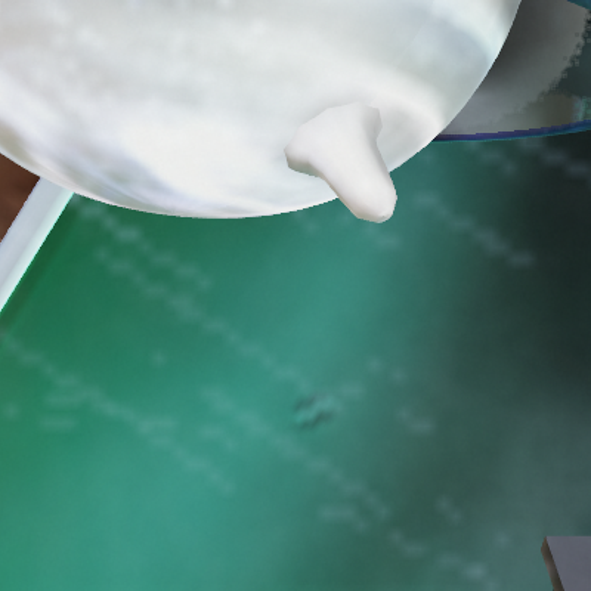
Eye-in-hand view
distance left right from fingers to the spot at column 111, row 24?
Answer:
1.7 centimetres to the left
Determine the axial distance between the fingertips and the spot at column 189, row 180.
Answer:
2.4 centimetres
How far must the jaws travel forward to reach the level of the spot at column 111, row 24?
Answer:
1.8 centimetres
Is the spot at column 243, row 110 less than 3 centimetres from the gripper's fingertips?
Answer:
No
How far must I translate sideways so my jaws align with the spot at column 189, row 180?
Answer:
0.8 centimetres to the left
